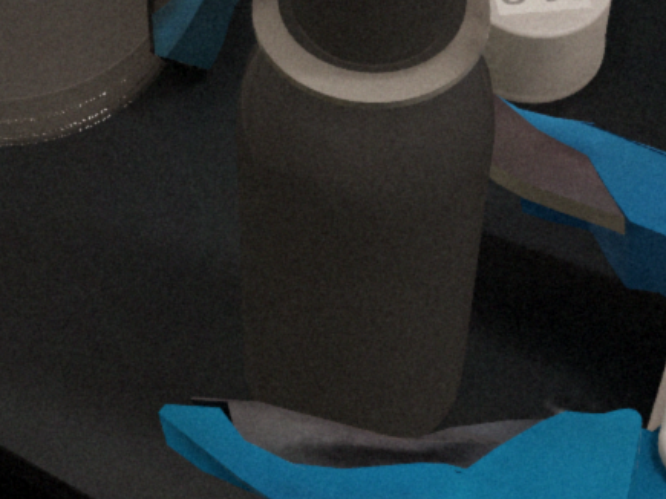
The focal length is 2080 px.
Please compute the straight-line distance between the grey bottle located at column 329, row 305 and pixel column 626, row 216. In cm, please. Roughly 7.2 centimetres.
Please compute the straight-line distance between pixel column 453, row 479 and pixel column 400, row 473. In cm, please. Roughly 1.1 centimetres.
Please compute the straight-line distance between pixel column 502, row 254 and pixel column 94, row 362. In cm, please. Roughly 10.4 centimetres.
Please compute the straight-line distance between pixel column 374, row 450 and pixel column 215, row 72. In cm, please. Roughly 16.0 centimetres.
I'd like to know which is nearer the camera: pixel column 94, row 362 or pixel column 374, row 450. Pixel column 374, row 450.
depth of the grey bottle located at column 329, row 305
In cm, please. Roughly 42.9 centimetres.
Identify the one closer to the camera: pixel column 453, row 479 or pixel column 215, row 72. Pixel column 453, row 479.
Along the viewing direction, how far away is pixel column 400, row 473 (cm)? Roughly 41.2 centimetres.
